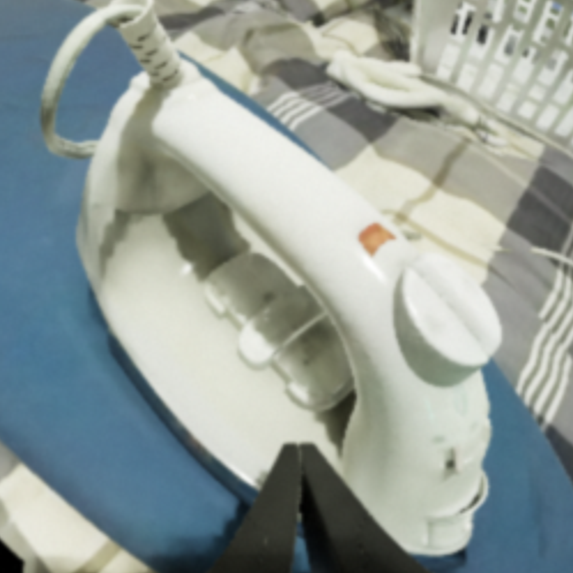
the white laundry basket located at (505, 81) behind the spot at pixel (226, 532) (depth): 31 cm.
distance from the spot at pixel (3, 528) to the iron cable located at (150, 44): 23 cm.
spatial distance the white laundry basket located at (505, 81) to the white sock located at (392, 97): 20 cm.
